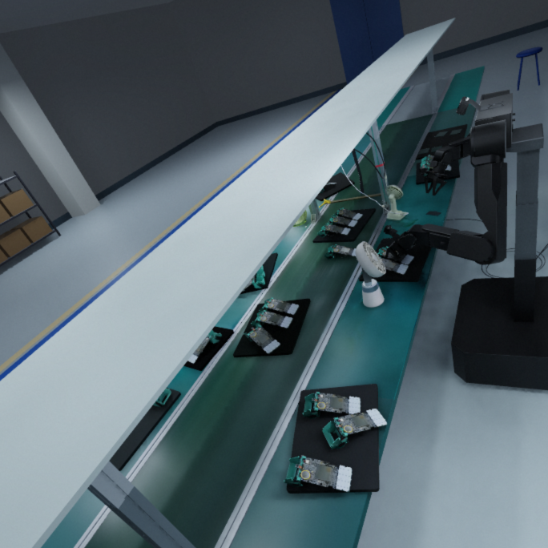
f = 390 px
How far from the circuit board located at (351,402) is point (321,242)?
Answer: 1187 millimeters
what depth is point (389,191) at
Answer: 2066 millimeters
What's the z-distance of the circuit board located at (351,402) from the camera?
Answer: 1154 millimeters
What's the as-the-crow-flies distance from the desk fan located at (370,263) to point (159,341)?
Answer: 850 millimeters
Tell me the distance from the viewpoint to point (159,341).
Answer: 854 millimeters
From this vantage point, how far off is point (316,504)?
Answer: 948 millimeters
